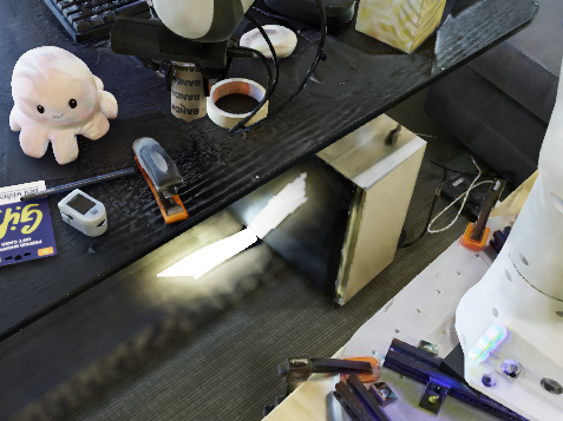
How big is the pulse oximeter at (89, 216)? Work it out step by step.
Real span ≈ 6.6 cm
Edges: (62, 200), (107, 226)
Span in pixels = √((107 - 62)² + (226 - 200)²) = 52 px
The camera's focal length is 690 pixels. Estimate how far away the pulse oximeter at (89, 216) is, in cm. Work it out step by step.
Distance = focal length · real span / span in pixels = 690 · 6.6 / 52 = 87.6 cm
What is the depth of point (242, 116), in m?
1.025
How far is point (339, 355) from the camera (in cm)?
77.4
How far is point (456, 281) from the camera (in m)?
0.839
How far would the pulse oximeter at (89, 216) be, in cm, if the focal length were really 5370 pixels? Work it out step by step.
Distance = focal length · real span / span in pixels = 5370 · 6.6 / 52 = 681.6 cm
